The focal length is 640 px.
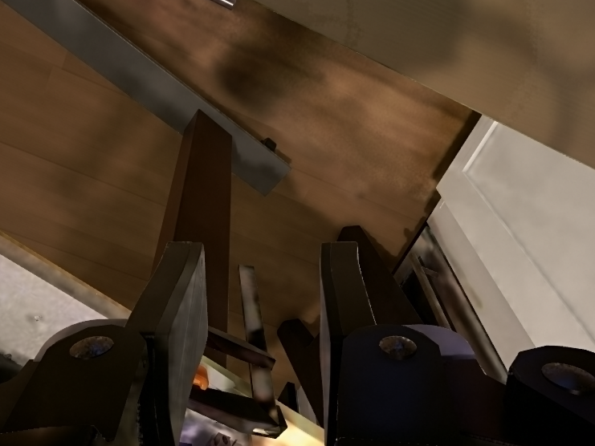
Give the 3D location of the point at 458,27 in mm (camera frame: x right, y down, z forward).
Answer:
(84, -102, 336)

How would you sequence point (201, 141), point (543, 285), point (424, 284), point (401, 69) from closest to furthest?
point (401, 69) → point (543, 285) → point (201, 141) → point (424, 284)

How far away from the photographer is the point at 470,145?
3.917ft

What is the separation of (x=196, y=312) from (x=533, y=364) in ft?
0.193

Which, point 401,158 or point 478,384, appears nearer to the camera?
point 478,384

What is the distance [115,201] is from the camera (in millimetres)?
1357

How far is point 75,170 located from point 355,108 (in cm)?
58.7

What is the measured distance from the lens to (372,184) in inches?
54.32

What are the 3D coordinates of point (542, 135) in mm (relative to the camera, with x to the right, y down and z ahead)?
(140, -50, 367)

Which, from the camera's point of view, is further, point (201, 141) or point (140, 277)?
point (140, 277)

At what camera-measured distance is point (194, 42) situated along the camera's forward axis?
4.002 ft

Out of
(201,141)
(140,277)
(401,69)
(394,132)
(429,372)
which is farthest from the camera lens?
(140,277)

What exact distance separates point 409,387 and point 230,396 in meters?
0.436

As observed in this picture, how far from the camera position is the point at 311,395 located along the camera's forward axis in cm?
131.0

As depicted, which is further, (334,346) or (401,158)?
(401,158)

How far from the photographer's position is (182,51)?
1226mm

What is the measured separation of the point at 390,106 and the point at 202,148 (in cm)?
45.6

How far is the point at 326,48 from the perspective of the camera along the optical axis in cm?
124.2

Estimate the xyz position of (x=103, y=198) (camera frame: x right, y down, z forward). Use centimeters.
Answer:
(-40.7, -5.2, 135.2)

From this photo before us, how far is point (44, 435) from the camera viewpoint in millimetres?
54

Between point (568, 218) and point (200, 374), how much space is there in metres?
0.600

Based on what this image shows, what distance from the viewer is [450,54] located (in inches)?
13.45

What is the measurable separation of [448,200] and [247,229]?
1.471 ft
